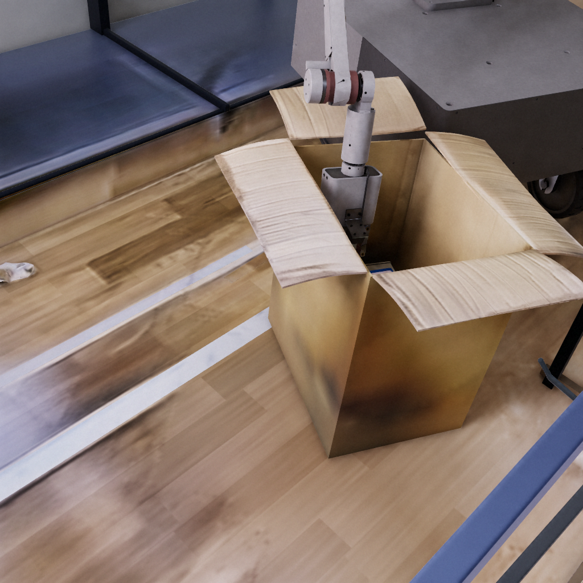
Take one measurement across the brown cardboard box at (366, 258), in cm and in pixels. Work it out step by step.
True size: about 46.3 cm
Edges: (271, 290), (537, 201)
Apparent size = sqrt((537 - 271)^2 + (290 - 201)^2) = 280 px
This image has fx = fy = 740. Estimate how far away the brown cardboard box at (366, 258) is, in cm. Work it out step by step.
Distance = focal length * true size / apparent size = 740 * 46.3 / 280 = 122.4 cm
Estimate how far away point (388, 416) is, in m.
1.144
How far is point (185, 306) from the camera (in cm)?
139.0
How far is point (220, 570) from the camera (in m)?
1.026
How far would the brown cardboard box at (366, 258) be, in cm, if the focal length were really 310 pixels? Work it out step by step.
Distance = focal length * true size / apparent size = 310 * 46.3 / 280 = 51.3 cm
